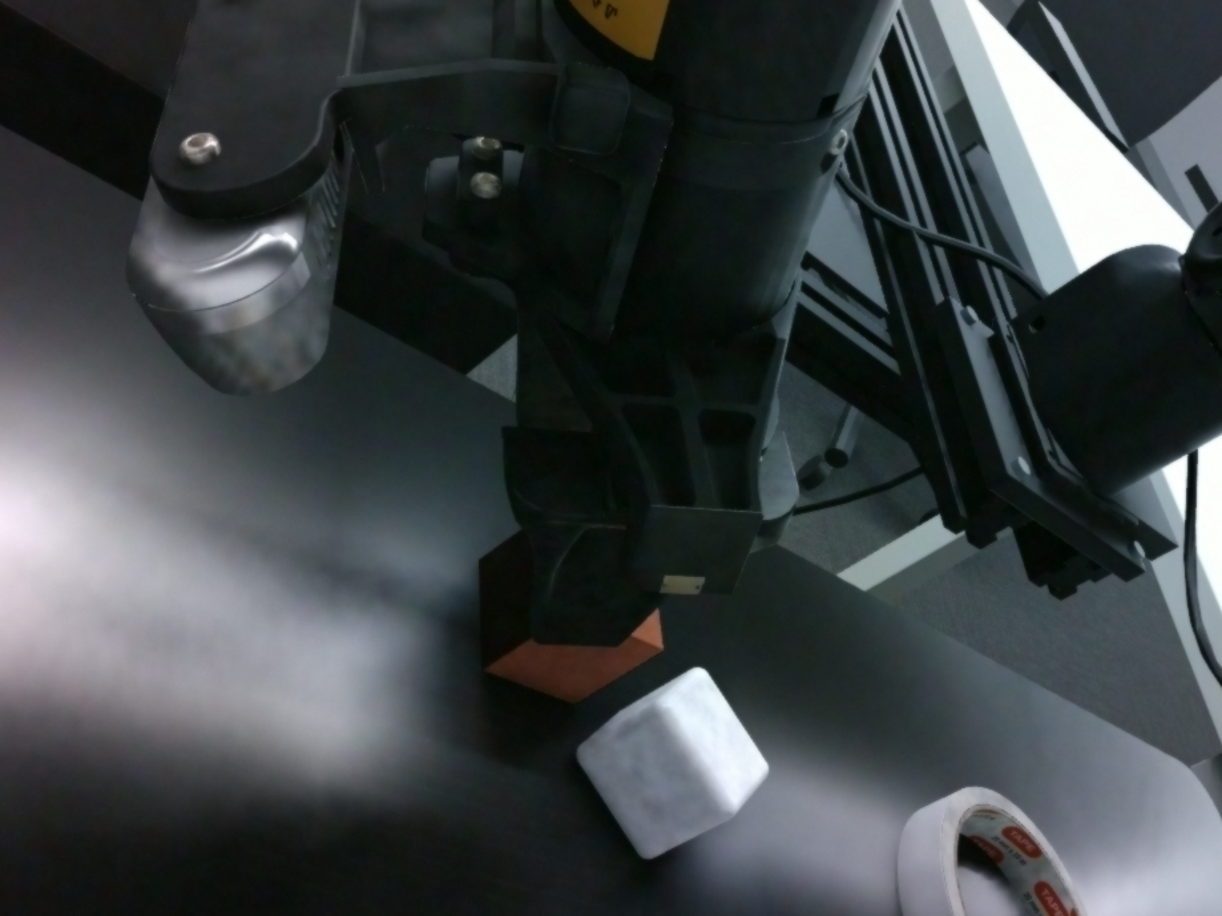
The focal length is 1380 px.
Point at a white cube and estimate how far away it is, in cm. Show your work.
Location: (702, 750)
Edge pixels: (608, 808), (740, 722)
Size in the image = √((740 − 608)² + (808 − 722)²) = 158 px
True size ≈ 4.1 cm
Distance = focal length × true size / size in the image = 1380 × 4.1 / 158 = 35.8 cm
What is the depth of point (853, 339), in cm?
65.8
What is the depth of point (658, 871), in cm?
36.3
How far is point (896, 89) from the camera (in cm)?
90.3
